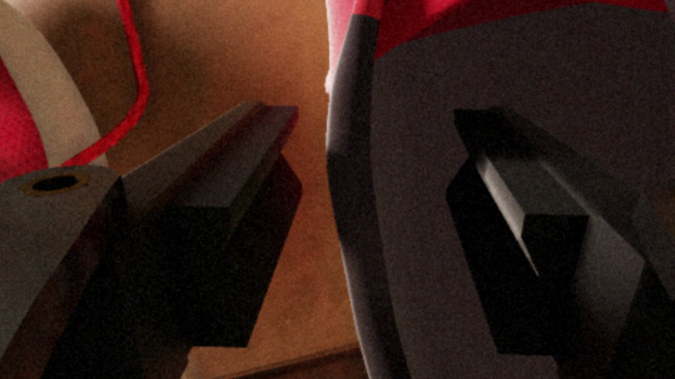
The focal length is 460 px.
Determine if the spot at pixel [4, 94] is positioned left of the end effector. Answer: yes
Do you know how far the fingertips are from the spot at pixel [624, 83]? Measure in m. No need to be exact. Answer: about 0.08 m
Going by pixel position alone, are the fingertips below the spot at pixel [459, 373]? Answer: no
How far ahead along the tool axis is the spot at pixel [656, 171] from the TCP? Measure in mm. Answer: about 20 mm
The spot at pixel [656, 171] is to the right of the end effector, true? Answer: yes
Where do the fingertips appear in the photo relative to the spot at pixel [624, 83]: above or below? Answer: below
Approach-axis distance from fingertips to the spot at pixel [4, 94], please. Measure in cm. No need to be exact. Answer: about 9 cm
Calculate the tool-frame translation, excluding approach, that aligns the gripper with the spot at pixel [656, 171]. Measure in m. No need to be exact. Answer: right by 0.08 m, down by 0.01 m
